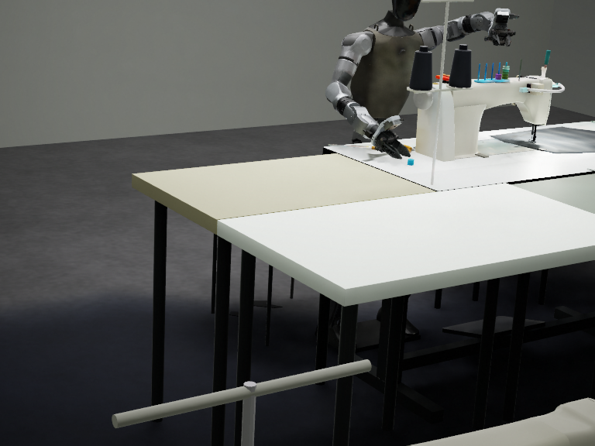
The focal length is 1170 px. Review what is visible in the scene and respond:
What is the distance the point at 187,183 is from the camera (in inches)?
125.82

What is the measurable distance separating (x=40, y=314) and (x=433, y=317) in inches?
56.78

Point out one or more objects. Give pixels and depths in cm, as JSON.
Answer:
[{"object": "grey fabric panel", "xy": [561, 135], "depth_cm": 405.7}, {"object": "thread cone", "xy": [417, 74], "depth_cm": 316.0}]

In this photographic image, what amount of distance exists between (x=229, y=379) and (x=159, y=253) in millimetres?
645

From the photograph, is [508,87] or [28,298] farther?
[28,298]

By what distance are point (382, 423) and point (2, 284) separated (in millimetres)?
1750

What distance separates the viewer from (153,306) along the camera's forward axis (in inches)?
131.50

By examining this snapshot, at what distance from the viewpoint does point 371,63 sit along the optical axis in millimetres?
3823

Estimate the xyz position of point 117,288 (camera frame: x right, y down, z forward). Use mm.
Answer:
(-693, 252, 4507)

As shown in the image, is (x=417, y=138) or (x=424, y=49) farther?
(x=417, y=138)

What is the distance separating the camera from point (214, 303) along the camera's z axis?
4290 mm

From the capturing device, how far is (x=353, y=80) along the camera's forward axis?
12.855ft

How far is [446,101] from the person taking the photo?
3.572 metres

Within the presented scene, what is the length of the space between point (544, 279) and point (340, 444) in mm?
2132

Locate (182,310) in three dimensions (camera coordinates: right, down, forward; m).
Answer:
(-0.424, 0.322, 4.321)

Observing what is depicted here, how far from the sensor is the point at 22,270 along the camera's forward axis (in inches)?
182.96

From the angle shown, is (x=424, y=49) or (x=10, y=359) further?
(x=10, y=359)

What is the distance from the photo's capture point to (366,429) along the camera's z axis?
3.463m
